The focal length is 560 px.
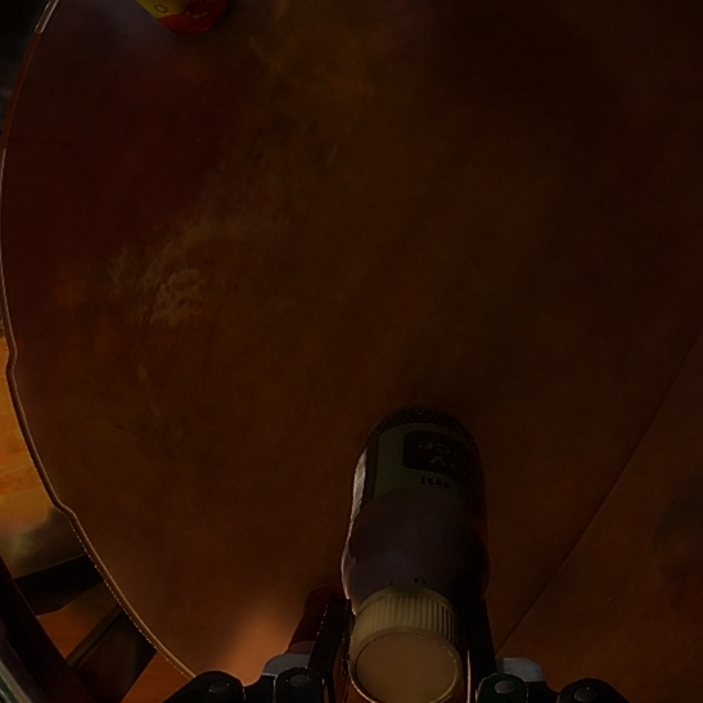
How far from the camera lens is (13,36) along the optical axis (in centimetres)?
69.5

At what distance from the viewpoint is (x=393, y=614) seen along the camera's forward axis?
14.1 centimetres

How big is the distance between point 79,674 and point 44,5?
0.941 m

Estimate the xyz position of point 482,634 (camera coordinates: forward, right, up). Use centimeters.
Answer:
(13.9, 3.4, -7.8)

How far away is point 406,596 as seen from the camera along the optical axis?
149 millimetres

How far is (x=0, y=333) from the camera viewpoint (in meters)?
1.223

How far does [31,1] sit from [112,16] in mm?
539

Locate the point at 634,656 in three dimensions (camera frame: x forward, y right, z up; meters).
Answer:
(0.370, 0.219, -0.252)

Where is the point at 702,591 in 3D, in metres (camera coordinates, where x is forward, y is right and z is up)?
(0.353, 0.268, -0.194)

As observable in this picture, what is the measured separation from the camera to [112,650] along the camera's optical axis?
65.1 centimetres

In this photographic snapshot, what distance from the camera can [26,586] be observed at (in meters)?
1.240

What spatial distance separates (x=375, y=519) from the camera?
0.191 m

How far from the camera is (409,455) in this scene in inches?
9.47

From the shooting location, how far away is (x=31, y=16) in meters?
0.686
